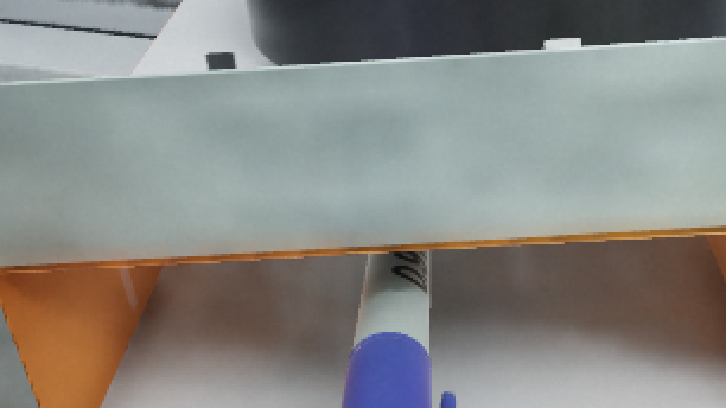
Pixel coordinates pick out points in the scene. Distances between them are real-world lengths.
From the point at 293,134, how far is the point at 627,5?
3.43 inches

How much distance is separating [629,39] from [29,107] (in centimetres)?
11.2

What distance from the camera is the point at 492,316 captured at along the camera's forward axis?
201 millimetres

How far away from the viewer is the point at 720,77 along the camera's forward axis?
0.11 metres

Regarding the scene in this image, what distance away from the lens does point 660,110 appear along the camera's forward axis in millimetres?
118

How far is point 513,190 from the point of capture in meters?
0.13

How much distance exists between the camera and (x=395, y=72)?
0.11m

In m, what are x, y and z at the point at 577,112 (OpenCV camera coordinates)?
(0.026, -0.011, 0.118)

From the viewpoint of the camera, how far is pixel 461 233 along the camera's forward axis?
5.67 inches

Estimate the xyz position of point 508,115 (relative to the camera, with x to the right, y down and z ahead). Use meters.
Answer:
(0.017, -0.011, 0.119)

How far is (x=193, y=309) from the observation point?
0.707 feet

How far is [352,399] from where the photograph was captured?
133 millimetres

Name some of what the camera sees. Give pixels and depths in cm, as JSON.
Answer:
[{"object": "marker", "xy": [385, 307], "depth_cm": 15.4}]

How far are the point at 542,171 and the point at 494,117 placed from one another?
0.046 feet

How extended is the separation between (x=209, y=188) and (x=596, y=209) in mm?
53
